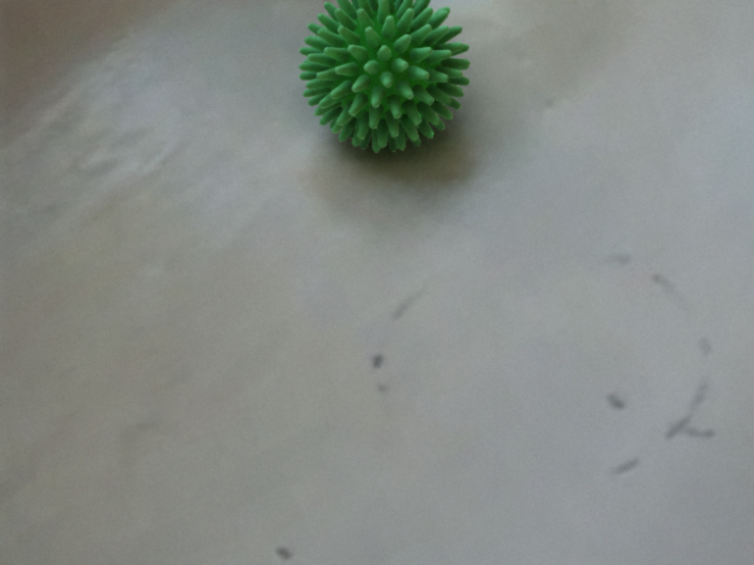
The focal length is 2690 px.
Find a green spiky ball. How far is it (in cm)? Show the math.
Position in the image: (406, 74)
Endpoints: (298, 76), (465, 76)
Size in pixels = 465 − 298 = 167 px
Real size ≈ 4.2 cm
Depth = focal length × real size / size in pixels = 2690 × 4.2 / 167 = 67.7 cm
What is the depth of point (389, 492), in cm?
58.1
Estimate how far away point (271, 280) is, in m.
0.630
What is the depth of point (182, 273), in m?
0.633
